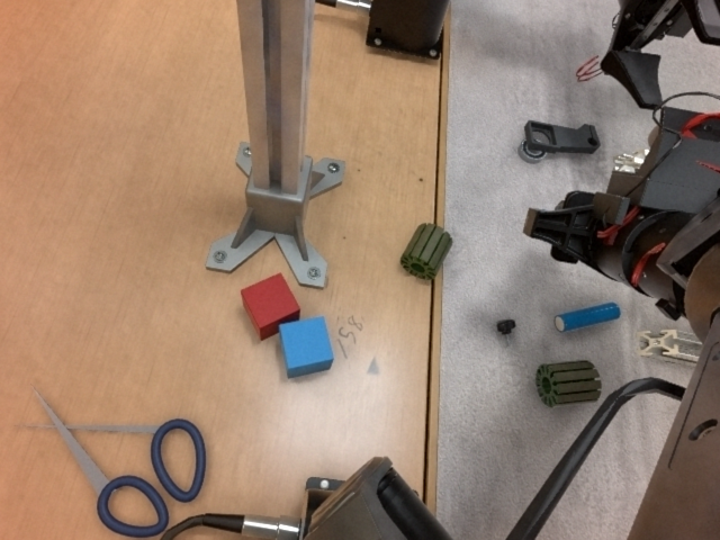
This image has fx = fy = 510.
Is the point at (x=316, y=403) or is the dark grey bracket plate at pixel (x=578, y=140) the farther one from the camera?

dark grey bracket plate at pixel (x=578, y=140)

Depth of the green ribbed cylinder at pixel (x=428, y=250) from the viewer (centimetres)? Just the number.

49.6

How much more remote from the camera is the point at (x=491, y=17) than the point at (x=304, y=240) (centimetres)? Just the number.

20.4

how far away is the scissors at pixel (x=104, y=513) from the camera in this shot
(Unit: centimetres) Just the number.

40.0

What's the distance to the point at (x=581, y=152) from the camera position (centimetres)? Just the number.

61.0

If I drew a straight line from the scissors at pixel (x=104, y=513) to the green ribbed cylinder at pixel (x=428, y=250), how long would it be (centimetres)? Just the number.

35.1

For the log: distance between the dark grey bracket plate at pixel (x=578, y=140) and the point at (x=581, y=152) (centimetres)? Just the number.

1.5

